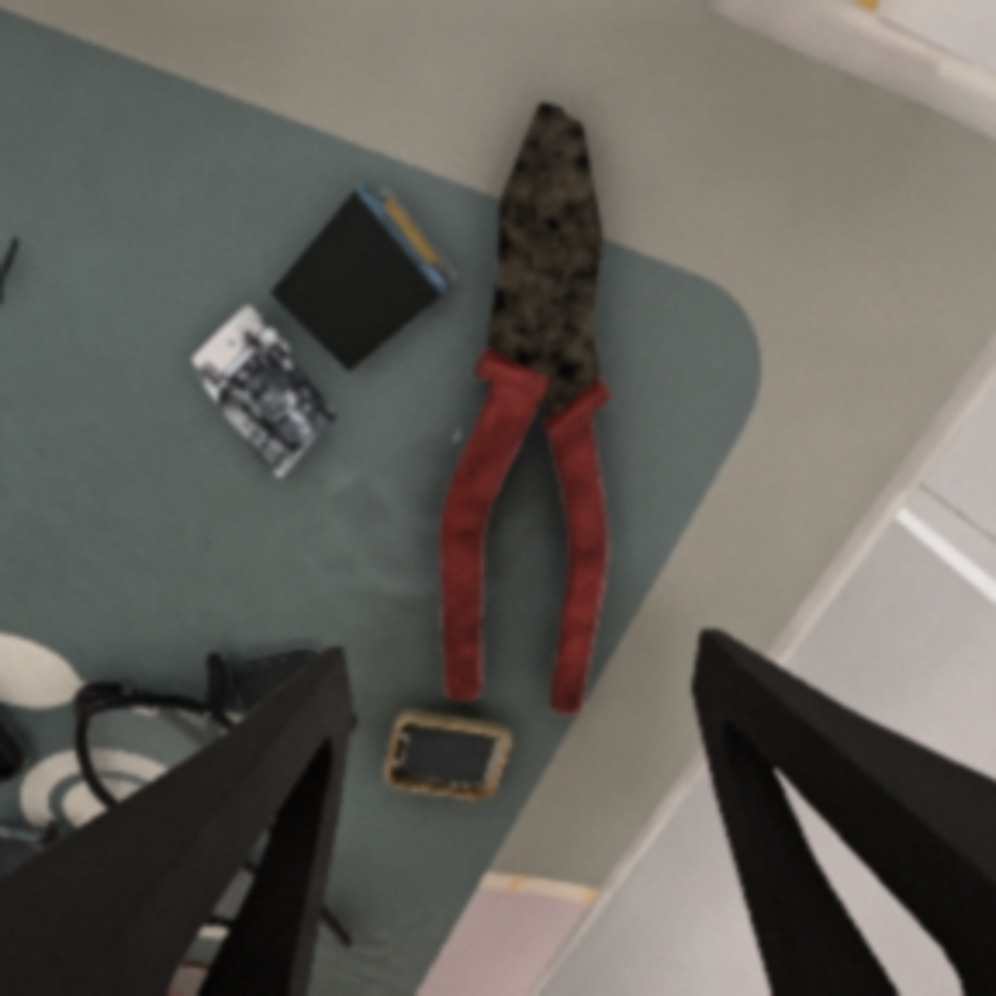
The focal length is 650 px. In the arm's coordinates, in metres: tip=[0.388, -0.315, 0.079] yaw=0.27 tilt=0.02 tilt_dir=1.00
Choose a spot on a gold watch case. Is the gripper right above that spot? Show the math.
Gold watch case: pixel (444, 762)
Spot straight below the gripper: (503, 476)
Gap right in the image ≈ -0.023 m
Gap up in the image ≈ -0.113 m
Image right, in the arm's axes = (cos(yaw), sin(yaw)) = (cos(0.27), sin(0.27)) = (0.964, 0.267)
Image up, in the arm's axes = (-sin(yaw), cos(yaw)) = (-0.267, 0.964)
Move = gap right × image right + gap up × image up = -0.023 × (0.964, 0.267) + (-0.113) × (-0.267, 0.964) = (0.008, -0.115) m
Goal = tip + move = (0.388, -0.315) + (0.008, -0.115) = (0.396, -0.430) m
Distance to move = √(0.008² + (-0.115)²) = 0.115 m
Lined up (within 0.02 m)? 0.115 ≥ 0.02, so no
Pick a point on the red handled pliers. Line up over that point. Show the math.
Red handled pliers: pixel (558, 167)
Spot straight below the gripper: (503, 476)
Gap right in the image ≈ 0.014 m
Gap up in the image ≈ 0.076 m
Image right, in the arm's axes = (cos(yaw), sin(yaw)) = (cos(0.27), sin(0.27)) = (0.964, 0.267)
Image up, in the arm's axes = (-sin(yaw), cos(yaw)) = (-0.267, 0.964)
Move = gap right × image right + gap up × image up = 0.014 × (0.964, 0.267) + 0.076 × (-0.267, 0.964) = (-0.007, 0.077) m
Goal = tip + move = (0.388, -0.315) + (-0.007, 0.077) = (0.381, -0.238) m
Distance to move = √((-0.007)² + 0.077²) = 0.077 m
Lined up already (within 0.02 m)? 0.077 ≥ 0.02, so no
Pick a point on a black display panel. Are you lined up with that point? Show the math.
Black display panel: pixel (326, 285)
Spot straight below the gripper: (503, 476)
Gap right in the image ≈ -0.043 m
Gap up in the image ≈ 0.052 m
Image right, in the arm's axes = (cos(yaw), sin(yaw)) = (cos(0.27), sin(0.27)) = (0.964, 0.267)
Image up, in the arm's axes = (-sin(yaw), cos(yaw)) = (-0.267, 0.964)
Move = gap right × image right + gap up × image up = -0.043 × (0.964, 0.267) + 0.052 × (-0.267, 0.964) = (-0.055, 0.039) m
Goal = tip + move = (0.388, -0.315) + (-0.055, 0.039) = (0.333, -0.276) m
Distance to move = √((-0.055)² + 0.039²) = 0.067 m
Lined up (within 0.02 m)? 0.067 ≥ 0.02, so no
